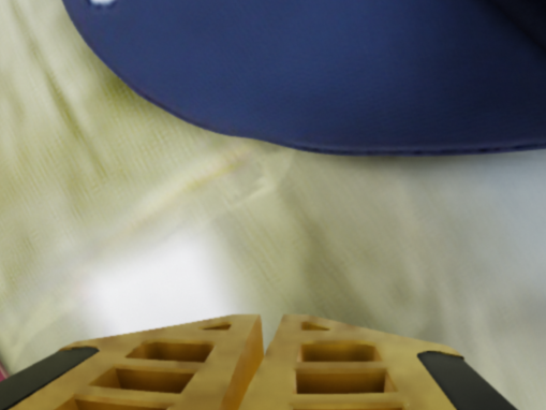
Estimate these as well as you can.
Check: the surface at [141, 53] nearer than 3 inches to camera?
No.
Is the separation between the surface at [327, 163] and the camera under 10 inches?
Yes.
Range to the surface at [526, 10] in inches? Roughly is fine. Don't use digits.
Three inches.
